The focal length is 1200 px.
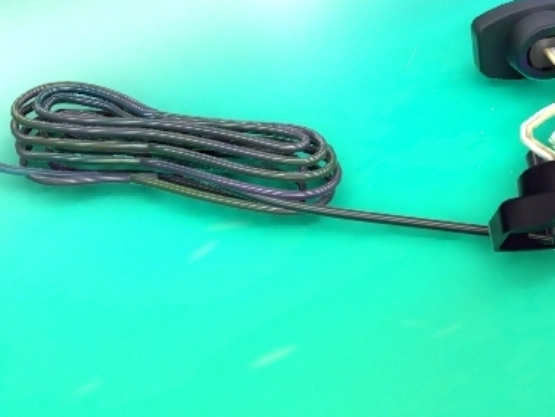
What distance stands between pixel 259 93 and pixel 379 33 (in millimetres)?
62

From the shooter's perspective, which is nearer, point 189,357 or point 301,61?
point 189,357

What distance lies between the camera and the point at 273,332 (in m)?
0.409

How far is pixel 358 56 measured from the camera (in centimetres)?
50.7

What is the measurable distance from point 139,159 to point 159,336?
0.246 ft

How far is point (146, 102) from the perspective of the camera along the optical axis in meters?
0.497

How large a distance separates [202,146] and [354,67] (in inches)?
3.49

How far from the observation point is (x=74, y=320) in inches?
16.53

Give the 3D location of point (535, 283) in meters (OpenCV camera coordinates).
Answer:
(0.089, 0.026, 0.414)

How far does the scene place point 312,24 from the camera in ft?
1.720

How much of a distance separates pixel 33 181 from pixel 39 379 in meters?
0.089

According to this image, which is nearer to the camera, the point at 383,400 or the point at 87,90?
the point at 383,400

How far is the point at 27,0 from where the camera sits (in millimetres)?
553

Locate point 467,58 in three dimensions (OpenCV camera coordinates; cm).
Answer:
(7.9, -6.2, 50.0)

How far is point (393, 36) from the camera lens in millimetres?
514

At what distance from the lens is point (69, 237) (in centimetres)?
44.7

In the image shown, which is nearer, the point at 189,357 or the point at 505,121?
the point at 189,357
